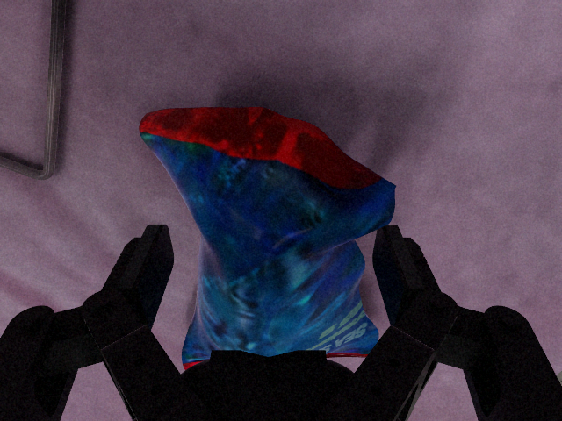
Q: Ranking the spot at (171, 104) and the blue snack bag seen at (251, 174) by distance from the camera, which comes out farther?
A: the spot at (171, 104)
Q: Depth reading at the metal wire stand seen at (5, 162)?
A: about 17.0 cm
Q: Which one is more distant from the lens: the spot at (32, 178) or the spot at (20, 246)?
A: the spot at (20, 246)
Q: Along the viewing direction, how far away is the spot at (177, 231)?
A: about 19.8 cm
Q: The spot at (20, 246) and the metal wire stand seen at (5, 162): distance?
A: about 5.7 cm
